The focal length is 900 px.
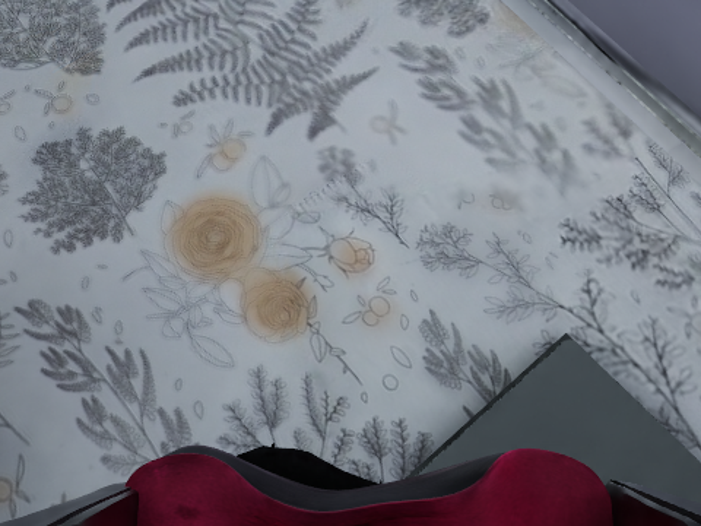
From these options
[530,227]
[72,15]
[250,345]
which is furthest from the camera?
[72,15]

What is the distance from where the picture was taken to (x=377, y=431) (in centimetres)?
34.3

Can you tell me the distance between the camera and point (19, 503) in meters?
0.33

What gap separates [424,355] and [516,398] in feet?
0.14

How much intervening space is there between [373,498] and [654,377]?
25.2cm

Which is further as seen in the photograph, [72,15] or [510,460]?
[72,15]

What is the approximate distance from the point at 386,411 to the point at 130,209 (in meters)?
0.14

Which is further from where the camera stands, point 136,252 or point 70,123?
point 70,123

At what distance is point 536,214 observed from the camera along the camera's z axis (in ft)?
1.26

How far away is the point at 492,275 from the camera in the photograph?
372 millimetres

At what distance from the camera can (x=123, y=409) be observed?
0.34m

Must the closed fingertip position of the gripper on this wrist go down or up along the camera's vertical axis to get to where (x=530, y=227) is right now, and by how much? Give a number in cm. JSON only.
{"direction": "up", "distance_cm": 4.6}

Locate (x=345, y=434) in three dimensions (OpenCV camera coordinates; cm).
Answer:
(-0.2, 6.5, 34.3)

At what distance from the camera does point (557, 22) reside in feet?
1.52

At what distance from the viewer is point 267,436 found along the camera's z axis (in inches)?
13.46

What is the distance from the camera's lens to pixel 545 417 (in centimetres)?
33.0

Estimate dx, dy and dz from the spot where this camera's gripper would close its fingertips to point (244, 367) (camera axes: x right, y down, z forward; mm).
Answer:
(-46, 11, 216)

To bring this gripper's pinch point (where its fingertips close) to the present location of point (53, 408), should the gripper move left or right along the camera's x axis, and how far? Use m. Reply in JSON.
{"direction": "left", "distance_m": 0.118}

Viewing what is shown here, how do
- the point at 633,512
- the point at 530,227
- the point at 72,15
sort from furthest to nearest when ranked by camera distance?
the point at 72,15
the point at 530,227
the point at 633,512

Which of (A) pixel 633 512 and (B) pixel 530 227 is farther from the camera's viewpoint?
(B) pixel 530 227

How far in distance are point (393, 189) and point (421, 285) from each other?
1.83 inches

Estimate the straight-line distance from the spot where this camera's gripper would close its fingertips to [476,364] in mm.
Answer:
223

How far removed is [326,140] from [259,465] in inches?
10.39

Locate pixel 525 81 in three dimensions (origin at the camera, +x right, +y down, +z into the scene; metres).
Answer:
(0.080, -0.083, 0.413)

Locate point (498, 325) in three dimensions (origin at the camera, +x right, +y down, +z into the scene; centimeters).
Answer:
(6.0, 2.5, 36.3)

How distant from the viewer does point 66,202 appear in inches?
15.05
